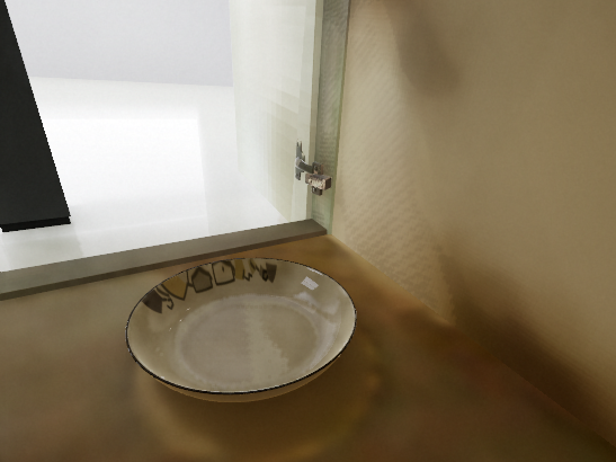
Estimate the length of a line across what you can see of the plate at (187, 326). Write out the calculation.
Actual span ≈ 19.7 cm
Edge pixels: (125, 330), (354, 330)
Span in the image = 354 - 125 = 229 px
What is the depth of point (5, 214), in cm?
66.8
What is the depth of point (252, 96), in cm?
71.2
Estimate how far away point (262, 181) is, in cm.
75.9
